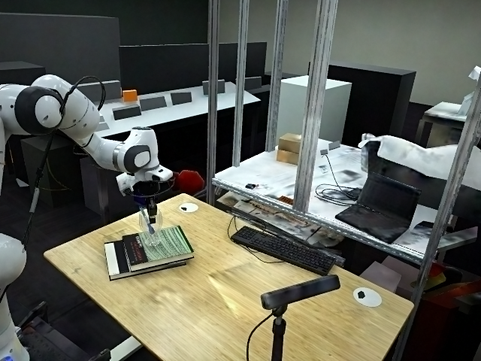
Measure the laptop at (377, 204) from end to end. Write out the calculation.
Real size ≈ 28.6 cm
Opposite edges: (359, 195), (411, 220)
Apparent size = √((411 − 359)² + (220 − 195)²) = 58 px
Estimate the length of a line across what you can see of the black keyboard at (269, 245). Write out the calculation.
Real size ≈ 43.2 cm
Opposite edges: (235, 233), (331, 268)
Apparent size = √((331 − 235)² + (268 − 233)²) = 102 px
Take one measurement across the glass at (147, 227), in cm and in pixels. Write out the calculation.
Real size ≈ 7.6 cm
Opposite edges: (140, 227), (161, 227)
Apparent size = 161 − 140 = 21 px
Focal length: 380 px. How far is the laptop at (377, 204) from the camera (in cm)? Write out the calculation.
Distance from the camera = focal length × real size / apparent size = 380 × 28.6 / 58 = 187.4 cm
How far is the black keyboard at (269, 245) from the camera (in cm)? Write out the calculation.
Distance from the camera = focal length × real size / apparent size = 380 × 43.2 / 102 = 160.9 cm
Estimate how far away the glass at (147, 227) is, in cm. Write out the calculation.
Distance from the camera = focal length × real size / apparent size = 380 × 7.6 / 21 = 137.5 cm
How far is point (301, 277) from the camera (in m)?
1.438
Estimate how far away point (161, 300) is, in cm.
128.8
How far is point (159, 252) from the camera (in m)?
1.436
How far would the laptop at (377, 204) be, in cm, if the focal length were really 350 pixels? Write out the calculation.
Distance from the camera = focal length × real size / apparent size = 350 × 28.6 / 58 = 172.6 cm
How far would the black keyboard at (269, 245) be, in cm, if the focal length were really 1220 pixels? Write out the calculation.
Distance from the camera = focal length × real size / apparent size = 1220 × 43.2 / 102 = 516.7 cm
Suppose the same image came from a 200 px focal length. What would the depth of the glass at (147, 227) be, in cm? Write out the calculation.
Distance from the camera = focal length × real size / apparent size = 200 × 7.6 / 21 = 72.4 cm
